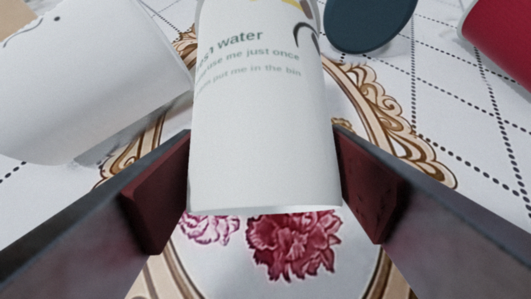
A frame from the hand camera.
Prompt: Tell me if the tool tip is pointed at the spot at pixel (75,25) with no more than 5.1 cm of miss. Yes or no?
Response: No

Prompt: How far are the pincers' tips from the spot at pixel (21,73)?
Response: About 11 cm.

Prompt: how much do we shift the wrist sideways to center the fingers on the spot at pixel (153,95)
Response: 6 cm to the left, approximately.

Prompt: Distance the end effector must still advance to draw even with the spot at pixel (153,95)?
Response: Still 4 cm.

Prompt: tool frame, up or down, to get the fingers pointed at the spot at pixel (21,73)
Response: Shift up.

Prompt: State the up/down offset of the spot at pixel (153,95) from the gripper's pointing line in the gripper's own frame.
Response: 2 cm up in the tool frame.

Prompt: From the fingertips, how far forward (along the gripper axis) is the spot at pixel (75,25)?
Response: 2 cm ahead.

